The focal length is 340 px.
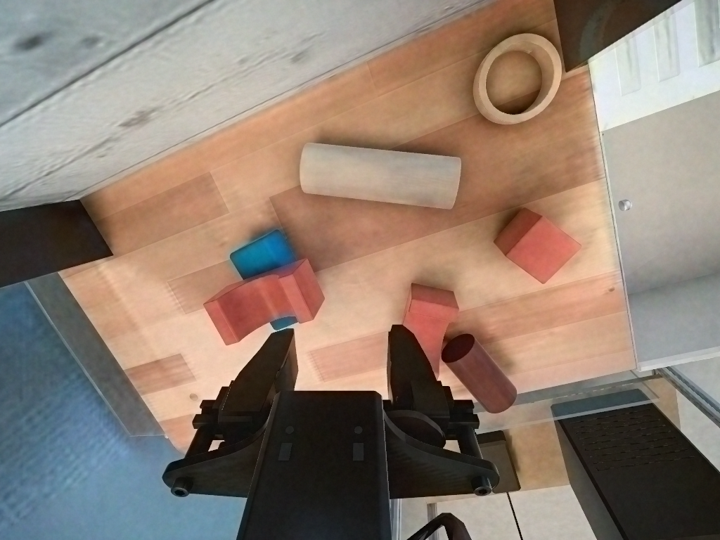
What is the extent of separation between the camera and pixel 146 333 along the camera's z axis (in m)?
0.282

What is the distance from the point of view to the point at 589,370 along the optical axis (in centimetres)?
24.0

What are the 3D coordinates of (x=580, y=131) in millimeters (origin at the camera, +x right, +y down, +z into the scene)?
(125, -78, 192)

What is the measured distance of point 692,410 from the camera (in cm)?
82.5

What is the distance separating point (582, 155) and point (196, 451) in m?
0.237

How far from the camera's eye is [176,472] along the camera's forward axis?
0.101 metres

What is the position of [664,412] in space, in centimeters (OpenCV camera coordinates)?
(58.2, 27.3, 64.7)

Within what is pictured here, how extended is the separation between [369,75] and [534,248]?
0.136 meters

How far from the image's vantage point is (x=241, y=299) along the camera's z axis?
0.206 meters

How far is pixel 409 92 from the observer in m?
0.196

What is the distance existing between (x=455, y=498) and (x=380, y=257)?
0.810 m

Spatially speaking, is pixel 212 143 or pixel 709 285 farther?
pixel 709 285

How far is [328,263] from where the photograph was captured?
23.9 cm

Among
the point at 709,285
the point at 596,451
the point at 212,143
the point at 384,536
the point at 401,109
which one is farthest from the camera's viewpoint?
the point at 596,451

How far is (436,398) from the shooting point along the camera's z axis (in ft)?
0.378

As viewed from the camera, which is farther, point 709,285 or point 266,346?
point 709,285

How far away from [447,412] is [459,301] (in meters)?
0.134
